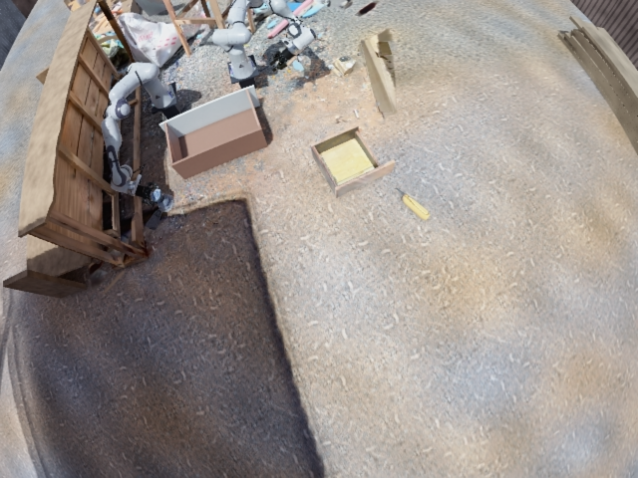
The camera sees the open wooden box seen at column 346, row 148 at a depth of 2.0 m.
The real-world distance between the plank seen at column 373, row 62 and the open wooden box seen at column 346, row 148 is approximately 0.8 m.
Between the spot at column 309, row 34 and the plank seen at column 373, row 62, the one closer to the camera is the spot at column 309, row 34.
The spot at column 352, row 187 lies at roughly 1.9 m from the camera.
Taking depth into account, the spot at column 106, row 255 and the spot at column 309, row 34 are 1.8 m apart.
Ranking the spot at column 106, row 255 and the spot at column 22, row 208 by depth, the farther comes out as the spot at column 106, row 255.
The z-distance from the camera to the spot at column 231, row 152 is 1.9 m.
The spot at column 352, row 187 and the spot at column 22, row 208 sit about 1.8 m from each other.
